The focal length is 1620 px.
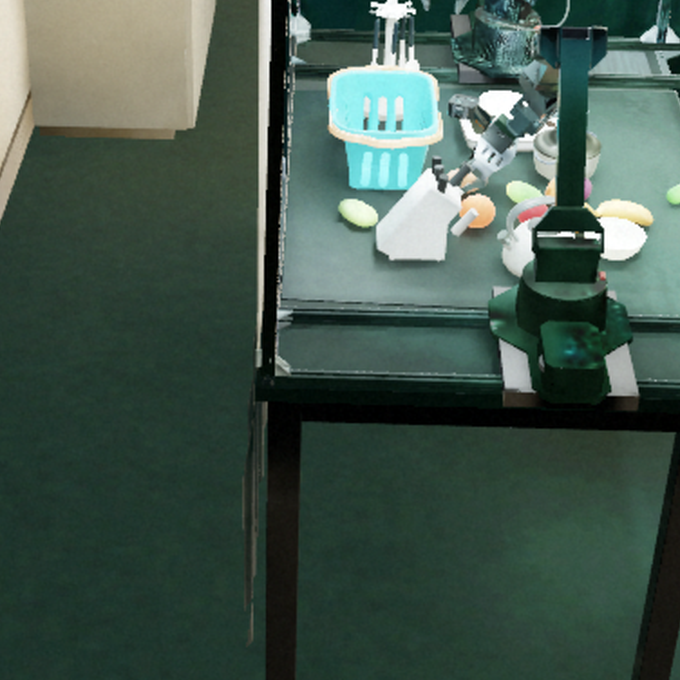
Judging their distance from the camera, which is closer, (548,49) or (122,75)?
(548,49)

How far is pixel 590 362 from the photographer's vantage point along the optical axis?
2.241 metres

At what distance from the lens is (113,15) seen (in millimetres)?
4326

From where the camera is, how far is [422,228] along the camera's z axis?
2.568 m

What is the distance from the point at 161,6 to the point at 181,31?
8.8 cm

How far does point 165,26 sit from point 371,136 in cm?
180.0

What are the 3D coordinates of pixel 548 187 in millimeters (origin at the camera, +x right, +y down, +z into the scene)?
(355, -260, 2760)

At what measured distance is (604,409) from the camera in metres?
2.276

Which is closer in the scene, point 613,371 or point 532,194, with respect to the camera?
point 613,371

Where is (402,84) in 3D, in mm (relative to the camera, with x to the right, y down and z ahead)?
(112, -458, 2894)

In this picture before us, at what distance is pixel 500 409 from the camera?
237.9 centimetres

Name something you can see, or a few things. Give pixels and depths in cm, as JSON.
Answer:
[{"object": "white utensil stand", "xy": [391, 4], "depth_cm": 295.1}, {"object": "blue basket", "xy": [373, 165], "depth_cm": 275.3}, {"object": "white knife block", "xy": [398, 232], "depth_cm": 257.0}]

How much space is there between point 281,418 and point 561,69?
2.113 ft

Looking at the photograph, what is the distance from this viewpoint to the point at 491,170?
2.672 m

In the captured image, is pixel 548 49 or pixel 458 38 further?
pixel 458 38

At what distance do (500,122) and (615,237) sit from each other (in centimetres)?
27.0

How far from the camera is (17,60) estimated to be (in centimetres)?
436.8

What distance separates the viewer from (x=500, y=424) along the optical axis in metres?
2.394
